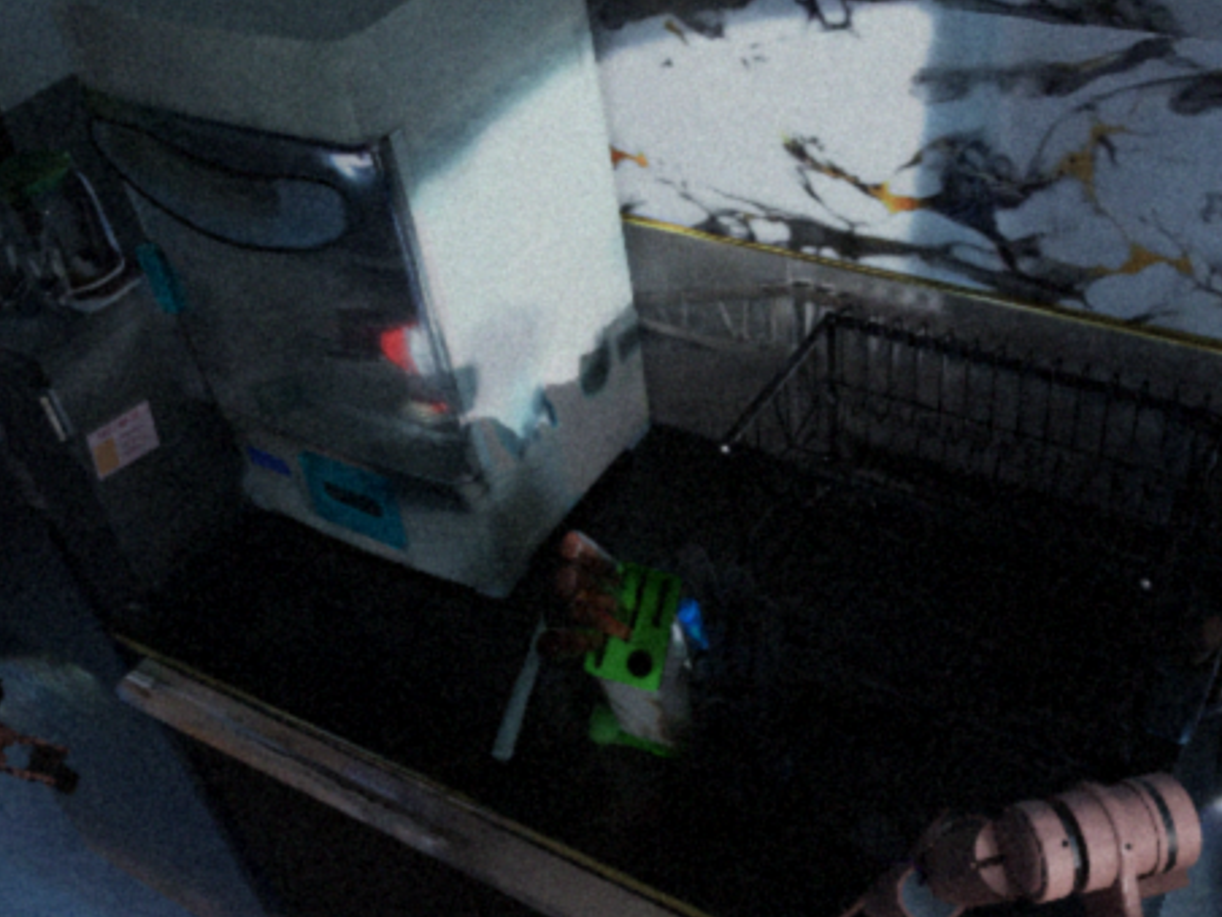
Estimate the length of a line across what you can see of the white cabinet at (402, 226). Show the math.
Physical span: about 50.4 cm
Opposite edges: (143, 267), (616, 194)
Span in the image = sqrt((616 - 143)^2 + (267 - 194)^2) = 479 px
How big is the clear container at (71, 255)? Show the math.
Physical span: about 16.4 cm
Opposite edges: (19, 154), (91, 297)
Span in the image = sqrt((91 - 19)^2 + (297 - 154)^2) = 160 px
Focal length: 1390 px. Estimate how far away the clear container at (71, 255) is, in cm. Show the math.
Distance = focal length * physical span / span in the image = 1390 * 16.4 / 160 = 142.5 cm
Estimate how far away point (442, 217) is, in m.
1.285
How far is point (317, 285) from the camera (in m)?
1.324
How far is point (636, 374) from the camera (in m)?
1.683
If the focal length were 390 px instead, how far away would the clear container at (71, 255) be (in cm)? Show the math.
Distance = focal length * physical span / span in the image = 390 * 16.4 / 160 = 40.0 cm
